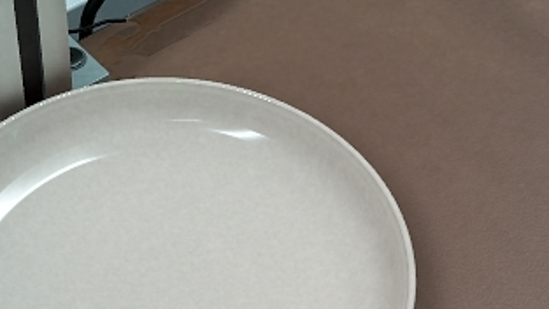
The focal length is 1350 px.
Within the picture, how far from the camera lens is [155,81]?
59.1 centimetres

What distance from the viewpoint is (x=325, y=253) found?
56.2 cm

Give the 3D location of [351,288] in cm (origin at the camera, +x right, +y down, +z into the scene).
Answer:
(3.1, 5.5, 54.9)

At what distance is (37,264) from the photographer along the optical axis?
0.552 metres

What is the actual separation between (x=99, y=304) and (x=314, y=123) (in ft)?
0.396

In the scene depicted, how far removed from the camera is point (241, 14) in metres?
0.665

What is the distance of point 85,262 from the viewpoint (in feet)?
1.823

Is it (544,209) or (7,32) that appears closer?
(7,32)

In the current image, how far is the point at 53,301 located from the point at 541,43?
0.277 m

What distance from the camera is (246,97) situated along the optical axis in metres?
0.591

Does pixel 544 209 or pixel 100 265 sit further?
pixel 544 209

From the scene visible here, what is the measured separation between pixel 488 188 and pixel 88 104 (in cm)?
18.0

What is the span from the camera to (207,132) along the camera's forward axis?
0.596 meters

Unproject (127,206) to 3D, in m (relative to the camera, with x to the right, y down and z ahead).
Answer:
(-0.063, 0.022, 0.575)

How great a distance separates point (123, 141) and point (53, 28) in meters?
0.059

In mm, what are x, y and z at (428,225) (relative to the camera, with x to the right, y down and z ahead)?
(67, 31, 584)

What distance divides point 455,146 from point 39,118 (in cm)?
18.7

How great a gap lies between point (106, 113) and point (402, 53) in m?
0.152

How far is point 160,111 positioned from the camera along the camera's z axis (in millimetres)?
596

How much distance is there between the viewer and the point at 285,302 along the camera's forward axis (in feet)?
1.795
